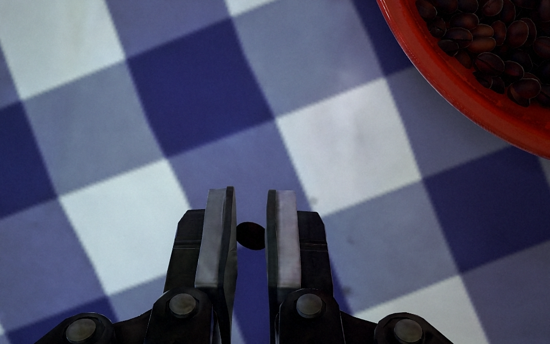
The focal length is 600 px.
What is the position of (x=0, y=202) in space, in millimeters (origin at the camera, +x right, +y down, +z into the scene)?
(-106, 12, 233)

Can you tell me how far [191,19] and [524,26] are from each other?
11.7 cm

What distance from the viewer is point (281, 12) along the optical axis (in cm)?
22.5

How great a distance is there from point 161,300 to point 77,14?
147 mm

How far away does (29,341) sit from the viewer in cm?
23.7

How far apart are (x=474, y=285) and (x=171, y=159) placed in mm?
127

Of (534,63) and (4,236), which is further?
(4,236)

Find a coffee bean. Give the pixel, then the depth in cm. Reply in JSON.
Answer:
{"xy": [518, 34], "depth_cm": 19.9}

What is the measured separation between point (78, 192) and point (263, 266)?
77 mm

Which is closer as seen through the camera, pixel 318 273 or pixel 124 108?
pixel 318 273

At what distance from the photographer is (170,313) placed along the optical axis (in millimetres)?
115

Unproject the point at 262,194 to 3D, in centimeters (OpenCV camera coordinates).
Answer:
(-0.5, 0.9, 23.1)

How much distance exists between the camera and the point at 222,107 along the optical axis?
22.8cm

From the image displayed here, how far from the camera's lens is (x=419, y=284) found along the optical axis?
0.232m

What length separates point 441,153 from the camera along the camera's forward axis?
228 mm

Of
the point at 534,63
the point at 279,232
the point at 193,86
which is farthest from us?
the point at 193,86

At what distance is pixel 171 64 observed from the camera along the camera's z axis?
227 mm

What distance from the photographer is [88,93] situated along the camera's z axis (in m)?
0.228
